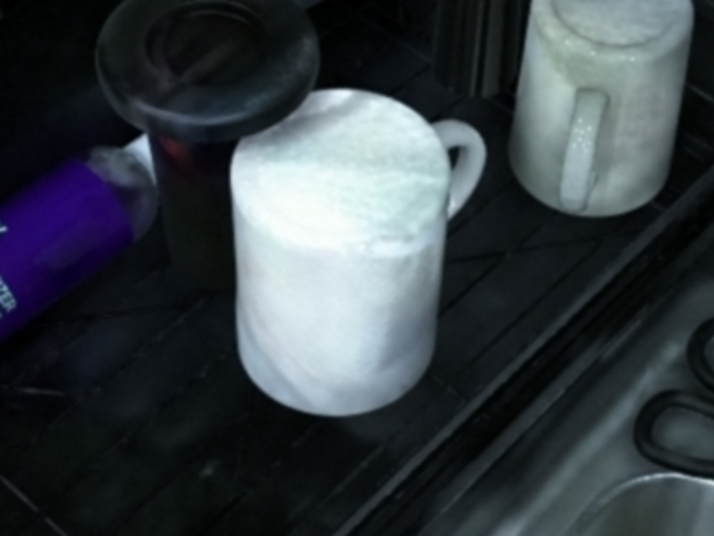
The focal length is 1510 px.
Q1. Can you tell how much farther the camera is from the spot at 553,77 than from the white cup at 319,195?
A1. 8.7 centimeters

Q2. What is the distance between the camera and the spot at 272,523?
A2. 64.7 centimeters

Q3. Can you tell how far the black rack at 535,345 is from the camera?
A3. 57.3 centimeters

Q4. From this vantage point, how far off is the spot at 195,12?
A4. 61.2 centimeters

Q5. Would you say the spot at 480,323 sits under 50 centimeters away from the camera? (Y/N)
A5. N

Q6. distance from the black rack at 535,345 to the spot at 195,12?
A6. 19.2 centimeters

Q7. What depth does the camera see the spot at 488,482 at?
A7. 67.1 centimeters

